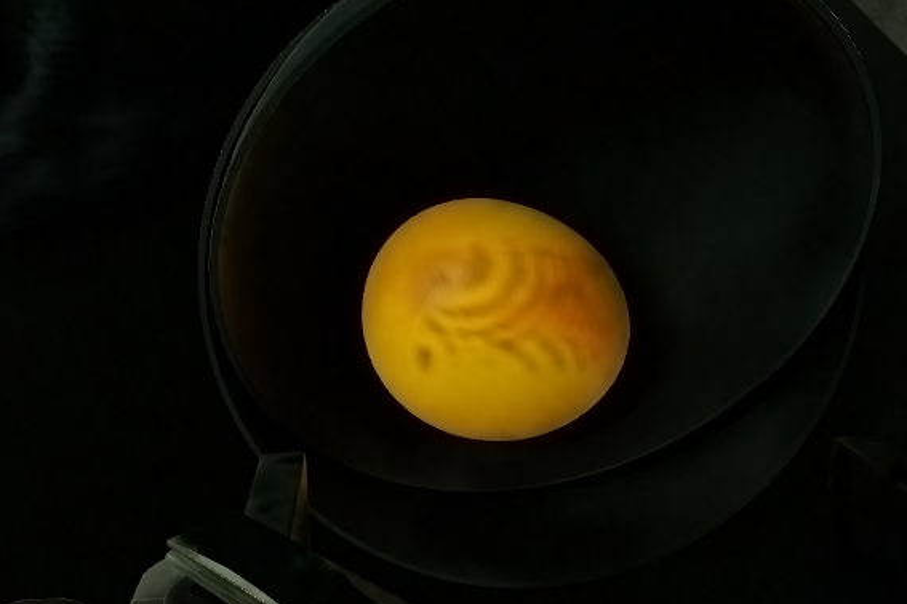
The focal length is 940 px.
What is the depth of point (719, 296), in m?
0.266
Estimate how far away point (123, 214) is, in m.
0.291
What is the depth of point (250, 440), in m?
0.244
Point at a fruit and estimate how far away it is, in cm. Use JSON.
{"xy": [496, 318], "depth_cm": 22.9}
